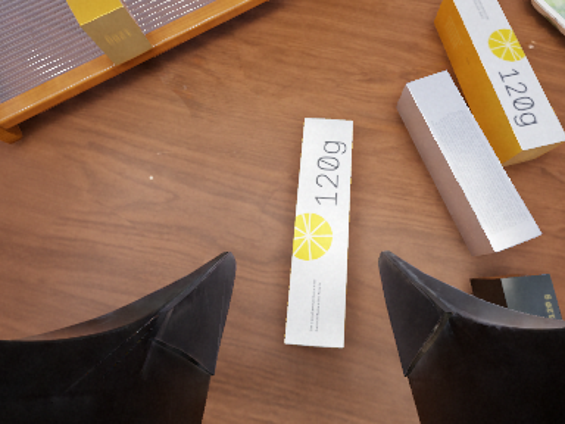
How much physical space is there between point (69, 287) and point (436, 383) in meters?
0.304

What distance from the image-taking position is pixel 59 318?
0.271m

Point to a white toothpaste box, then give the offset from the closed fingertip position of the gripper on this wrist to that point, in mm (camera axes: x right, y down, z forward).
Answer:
[325,215], offset (25, -16, 80)

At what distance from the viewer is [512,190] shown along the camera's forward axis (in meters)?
0.209

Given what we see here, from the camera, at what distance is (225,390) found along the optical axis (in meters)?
0.237

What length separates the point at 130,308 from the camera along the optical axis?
0.088m

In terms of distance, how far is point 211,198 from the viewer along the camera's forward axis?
28.1 cm

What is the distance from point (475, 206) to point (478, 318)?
0.186 m

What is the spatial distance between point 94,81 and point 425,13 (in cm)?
36.4

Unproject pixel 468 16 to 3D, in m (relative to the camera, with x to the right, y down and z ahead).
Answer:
(0.183, -0.192, 0.252)

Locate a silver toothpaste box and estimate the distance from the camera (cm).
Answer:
(493, 225), 20.4 cm

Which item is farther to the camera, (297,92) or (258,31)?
(258,31)

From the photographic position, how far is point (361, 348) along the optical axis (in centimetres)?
23.0

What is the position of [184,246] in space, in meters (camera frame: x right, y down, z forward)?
(-0.088, 0.032, 0.273)

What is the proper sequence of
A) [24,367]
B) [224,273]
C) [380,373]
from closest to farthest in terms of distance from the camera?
[24,367], [224,273], [380,373]

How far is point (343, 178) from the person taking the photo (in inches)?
9.01

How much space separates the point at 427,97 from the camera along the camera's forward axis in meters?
0.239

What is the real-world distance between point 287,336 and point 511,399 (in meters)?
0.168

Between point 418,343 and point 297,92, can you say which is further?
point 297,92
